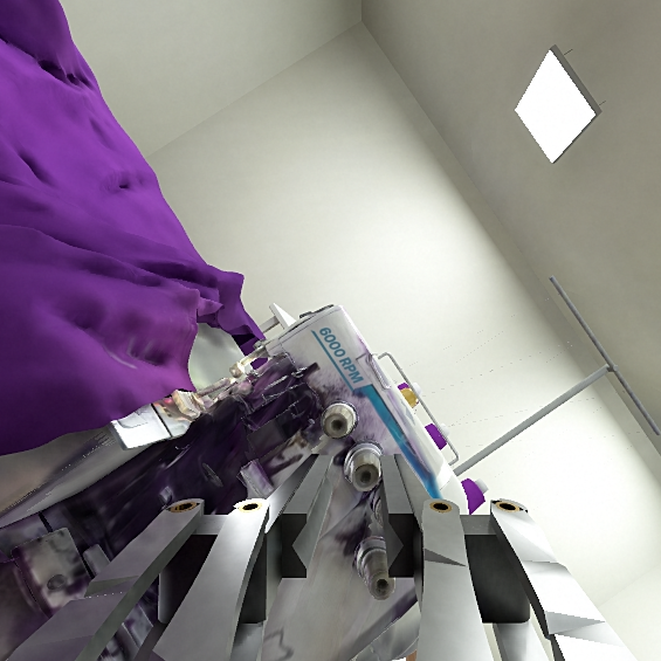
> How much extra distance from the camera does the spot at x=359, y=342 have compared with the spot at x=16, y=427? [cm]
8.8 centimetres
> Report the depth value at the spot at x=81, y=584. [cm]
14.7 centimetres
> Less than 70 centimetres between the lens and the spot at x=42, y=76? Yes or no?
yes
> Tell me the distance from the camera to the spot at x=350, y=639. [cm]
14.4 centimetres
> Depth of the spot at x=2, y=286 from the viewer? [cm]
14.3 centimetres
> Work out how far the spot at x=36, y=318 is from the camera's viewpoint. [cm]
14.1 centimetres
